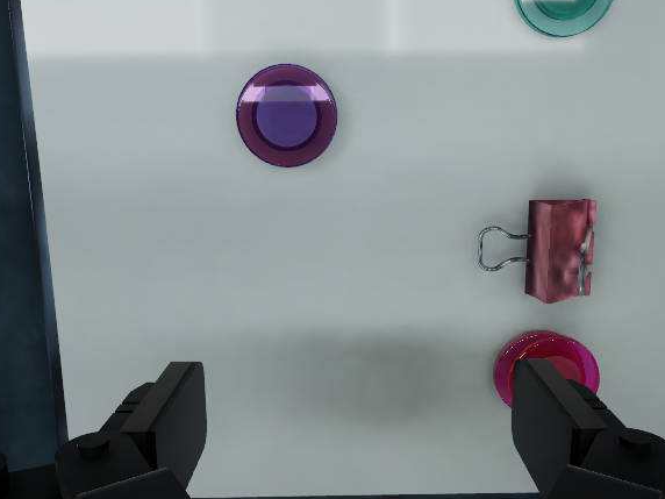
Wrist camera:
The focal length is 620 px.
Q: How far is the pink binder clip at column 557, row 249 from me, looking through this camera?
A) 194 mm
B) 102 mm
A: A)
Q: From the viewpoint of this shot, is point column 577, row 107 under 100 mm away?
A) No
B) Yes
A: A)
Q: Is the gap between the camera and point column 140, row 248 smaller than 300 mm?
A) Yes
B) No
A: A)
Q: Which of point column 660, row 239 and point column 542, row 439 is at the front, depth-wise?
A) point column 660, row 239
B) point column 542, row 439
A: B)
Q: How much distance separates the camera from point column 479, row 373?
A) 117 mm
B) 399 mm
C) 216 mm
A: C)
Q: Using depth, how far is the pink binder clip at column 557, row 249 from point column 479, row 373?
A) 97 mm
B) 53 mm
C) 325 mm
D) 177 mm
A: B)
